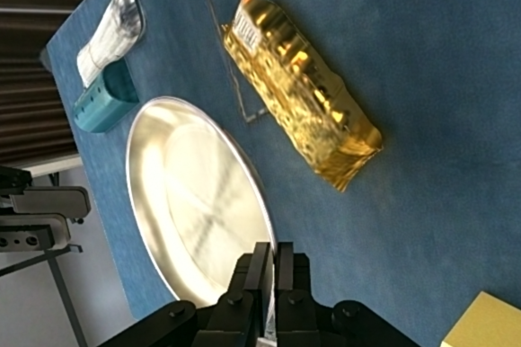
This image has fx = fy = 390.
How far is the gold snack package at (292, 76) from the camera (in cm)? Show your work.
Real size ≈ 16.4 cm
Opposite edges: (240, 2), (358, 169)
Size in the image = sqrt((358 - 240)^2 + (169 - 2)^2) = 204 px
Depth = focal length * real size / size in the image = 390 * 16.4 / 204 = 31.4 cm
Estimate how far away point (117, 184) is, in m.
0.718
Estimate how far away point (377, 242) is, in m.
0.342
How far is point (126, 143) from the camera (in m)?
0.639
